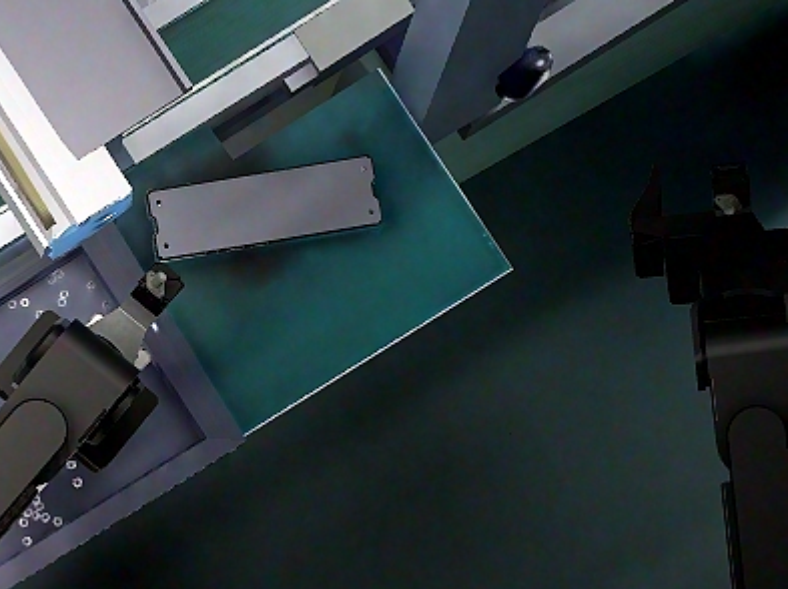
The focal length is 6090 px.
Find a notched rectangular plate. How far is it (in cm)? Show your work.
Position in the image: (297, 213)
Opposite edges: (156, 225), (374, 189)
Span in pixels = sqrt((374 - 156)**2 + (225 - 189)**2) = 221 px
True span ~ 16.0 cm
Depth = focal length * true span / span in pixels = 6090 * 16.0 / 221 = 440.9 cm
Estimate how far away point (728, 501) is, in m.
4.204
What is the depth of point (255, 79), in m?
4.403
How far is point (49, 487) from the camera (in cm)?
437.5
